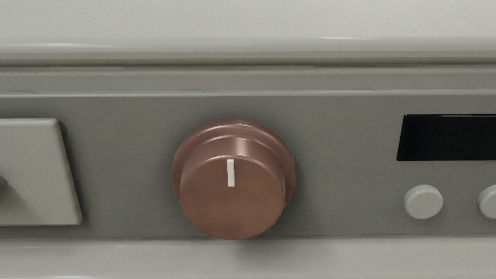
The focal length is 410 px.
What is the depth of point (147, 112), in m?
0.15
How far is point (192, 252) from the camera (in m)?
0.18
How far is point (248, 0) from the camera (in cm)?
21.0
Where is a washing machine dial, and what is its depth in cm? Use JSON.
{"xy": [225, 157], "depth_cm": 14.0}
